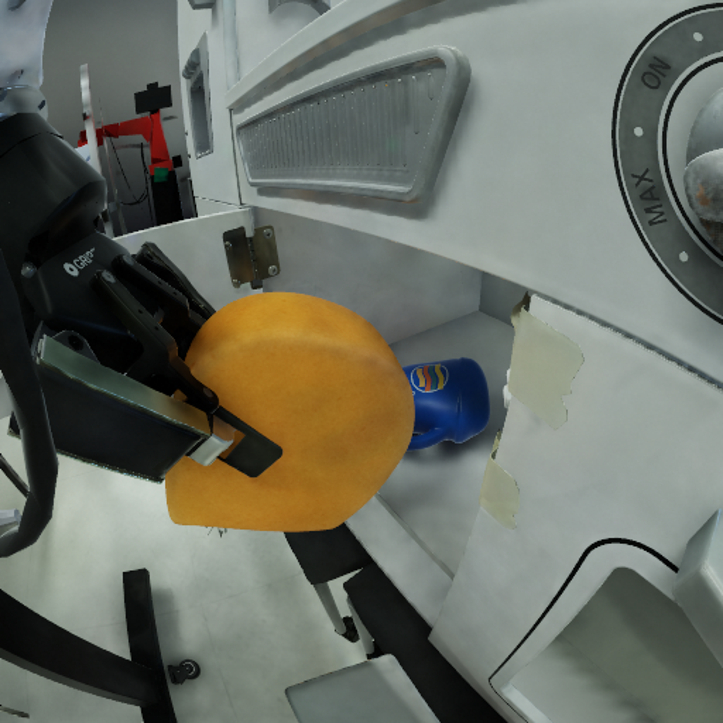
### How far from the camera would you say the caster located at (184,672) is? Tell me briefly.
Roughly 51.0 centimetres.

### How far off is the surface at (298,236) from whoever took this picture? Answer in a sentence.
The surface at (298,236) sits about 29.1 centimetres away.

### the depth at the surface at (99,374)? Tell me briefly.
7.8 centimetres.

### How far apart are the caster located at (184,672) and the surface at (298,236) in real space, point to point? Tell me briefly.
Estimated: 86.7 centimetres.

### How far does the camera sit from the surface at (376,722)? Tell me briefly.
Maybe 10.0 centimetres.

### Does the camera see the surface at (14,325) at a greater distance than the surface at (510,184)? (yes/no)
No

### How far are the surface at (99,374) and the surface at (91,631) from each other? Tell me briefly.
Estimated: 103.8 centimetres.

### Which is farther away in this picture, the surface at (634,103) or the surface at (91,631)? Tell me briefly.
The surface at (91,631), by depth.

